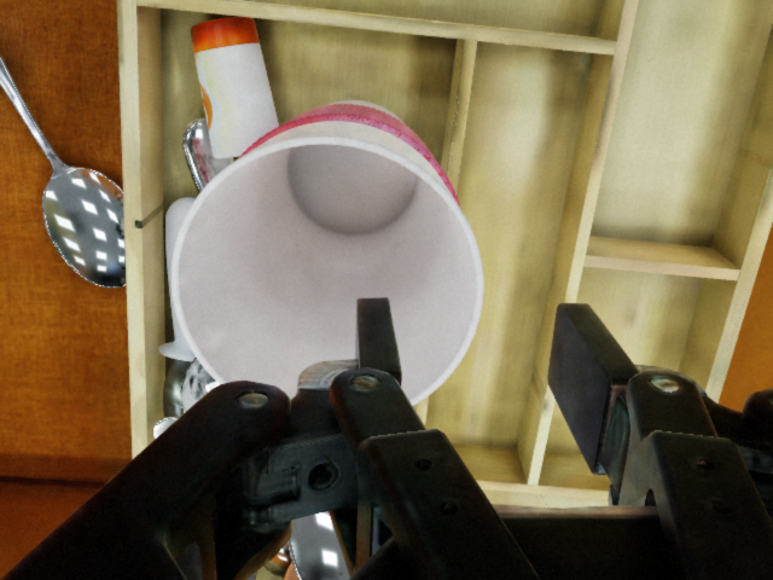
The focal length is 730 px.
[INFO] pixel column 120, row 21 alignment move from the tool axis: Left 12.3 centimetres, then up 6.5 centimetres.
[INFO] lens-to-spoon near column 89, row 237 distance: 49.5 centimetres.
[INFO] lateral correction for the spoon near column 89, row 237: Left 20.5 centimetres.
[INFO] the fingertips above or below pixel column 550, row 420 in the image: Above.
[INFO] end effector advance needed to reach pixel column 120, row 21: 18.2 centimetres.
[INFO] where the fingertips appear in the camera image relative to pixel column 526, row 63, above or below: Below.
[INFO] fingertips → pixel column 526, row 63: 22.0 centimetres.
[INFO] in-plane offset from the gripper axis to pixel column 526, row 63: Right 5.7 centimetres, then up 4.5 centimetres.
